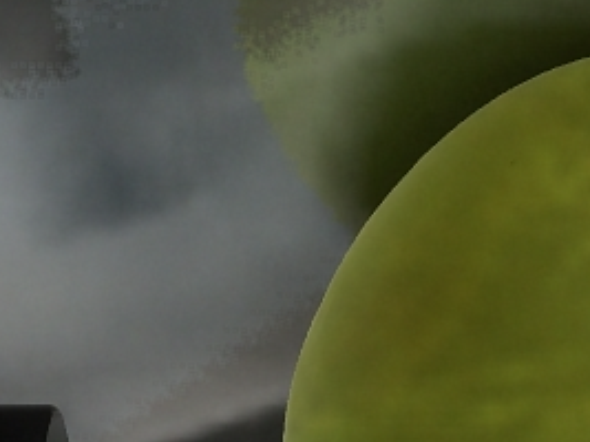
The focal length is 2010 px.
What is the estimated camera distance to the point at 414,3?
0.12 m

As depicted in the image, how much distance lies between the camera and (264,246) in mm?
146

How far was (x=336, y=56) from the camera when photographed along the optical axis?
128mm

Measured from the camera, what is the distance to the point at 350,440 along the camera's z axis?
0.12 metres

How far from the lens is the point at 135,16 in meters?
0.12

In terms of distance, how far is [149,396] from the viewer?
6.44 inches

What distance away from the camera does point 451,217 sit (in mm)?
114

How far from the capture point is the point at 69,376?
160 mm
